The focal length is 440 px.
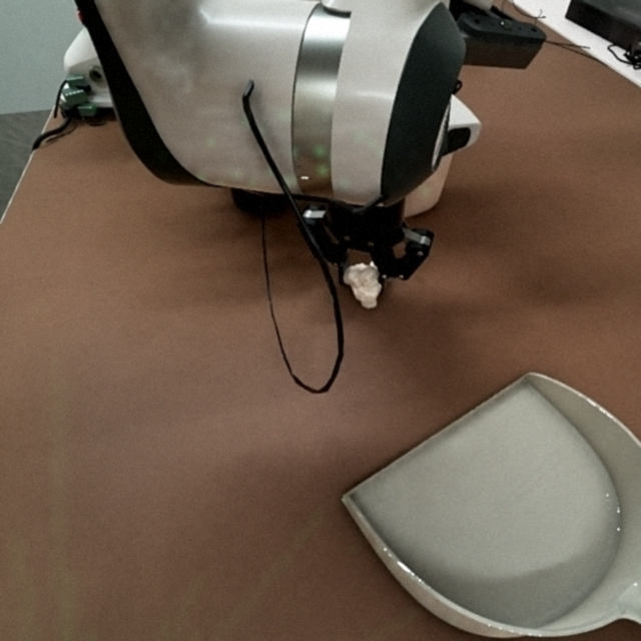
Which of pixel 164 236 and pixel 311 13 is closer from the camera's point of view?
pixel 311 13

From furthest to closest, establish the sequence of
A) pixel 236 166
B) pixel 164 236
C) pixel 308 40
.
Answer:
pixel 164 236, pixel 236 166, pixel 308 40

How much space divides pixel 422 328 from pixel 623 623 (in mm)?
290

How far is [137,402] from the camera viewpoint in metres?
0.427

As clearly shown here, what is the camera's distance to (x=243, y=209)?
24.26 inches

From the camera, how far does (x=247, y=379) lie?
1.457 feet

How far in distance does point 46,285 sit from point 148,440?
262mm

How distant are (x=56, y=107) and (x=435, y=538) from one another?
91.3 cm

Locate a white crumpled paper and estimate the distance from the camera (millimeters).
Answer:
[364, 279], 481 millimeters

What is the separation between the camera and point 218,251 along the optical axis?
1.865 ft

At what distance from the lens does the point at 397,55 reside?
19.0 centimetres

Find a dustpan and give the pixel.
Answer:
(548, 542)

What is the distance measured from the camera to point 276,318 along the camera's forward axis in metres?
0.495

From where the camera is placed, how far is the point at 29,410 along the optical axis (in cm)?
42.1

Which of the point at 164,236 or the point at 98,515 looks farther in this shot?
the point at 164,236

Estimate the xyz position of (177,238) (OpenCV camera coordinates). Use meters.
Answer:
(-0.190, -0.109, 0.585)

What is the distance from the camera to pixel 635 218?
61.5cm

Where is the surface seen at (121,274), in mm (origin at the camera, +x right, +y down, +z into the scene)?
(-245, -56, 540)

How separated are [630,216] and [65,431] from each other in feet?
2.455
